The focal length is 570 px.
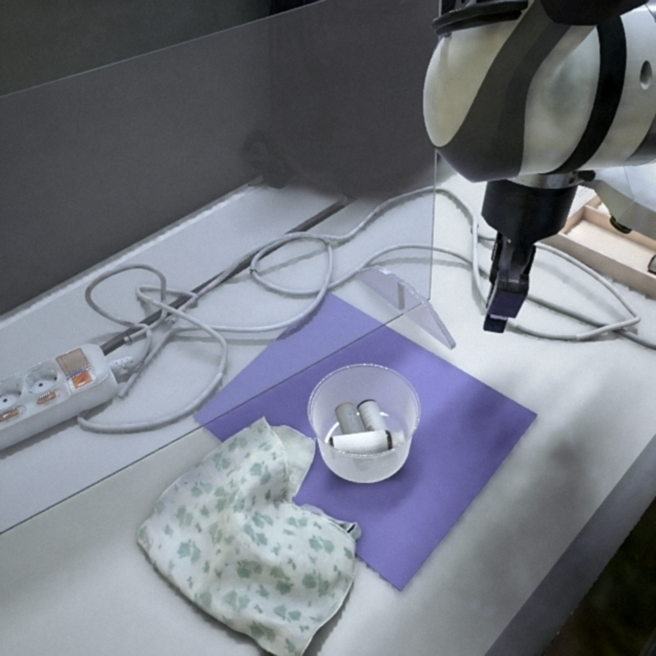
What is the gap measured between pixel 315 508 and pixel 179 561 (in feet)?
0.461

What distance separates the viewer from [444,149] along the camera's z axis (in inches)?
13.44

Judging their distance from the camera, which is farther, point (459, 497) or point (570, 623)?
point (570, 623)

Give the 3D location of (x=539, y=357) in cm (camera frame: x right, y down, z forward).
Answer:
(26.5, 3.7, 72.0)

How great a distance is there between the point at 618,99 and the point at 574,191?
0.178 metres

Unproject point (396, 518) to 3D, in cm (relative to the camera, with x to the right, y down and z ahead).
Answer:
(7.0, 19.4, 58.6)

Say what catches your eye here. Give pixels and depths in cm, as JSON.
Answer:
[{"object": "small bottle", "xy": [349, 417], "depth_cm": 64.0}, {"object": "light grey cable", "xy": [561, 309], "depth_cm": 76.1}]

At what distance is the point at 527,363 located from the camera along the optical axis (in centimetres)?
71.4

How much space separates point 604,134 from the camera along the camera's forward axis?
1.042 ft

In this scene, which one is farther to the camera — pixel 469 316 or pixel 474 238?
pixel 474 238

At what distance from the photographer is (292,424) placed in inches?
26.23

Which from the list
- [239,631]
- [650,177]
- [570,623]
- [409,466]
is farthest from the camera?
[570,623]

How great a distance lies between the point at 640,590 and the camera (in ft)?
3.946

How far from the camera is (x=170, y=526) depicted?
22.85 inches

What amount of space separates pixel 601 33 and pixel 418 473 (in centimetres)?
44.6

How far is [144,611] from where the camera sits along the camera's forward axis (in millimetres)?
540

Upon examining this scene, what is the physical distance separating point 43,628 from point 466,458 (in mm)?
447

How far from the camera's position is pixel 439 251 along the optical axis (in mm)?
862
